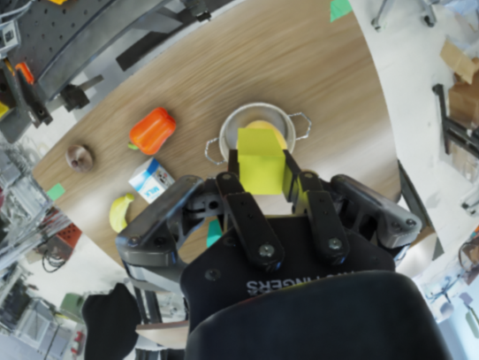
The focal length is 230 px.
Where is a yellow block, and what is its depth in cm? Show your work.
Pixel: (254, 155)
Edge pixels: (237, 161), (285, 161)
Size in pixels = 285 - 237 = 48 px
True size ≈ 3.0 cm
Distance = focal length * true size / size in pixels = 230 * 3.0 / 48 = 14.4 cm
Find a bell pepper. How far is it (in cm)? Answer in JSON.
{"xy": [158, 126], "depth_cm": 28.6}
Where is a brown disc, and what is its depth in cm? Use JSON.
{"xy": [86, 163], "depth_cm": 34.1}
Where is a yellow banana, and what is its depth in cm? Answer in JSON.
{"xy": [118, 222], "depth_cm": 37.7}
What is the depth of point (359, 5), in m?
0.77
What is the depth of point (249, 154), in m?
0.15
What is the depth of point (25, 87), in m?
0.26
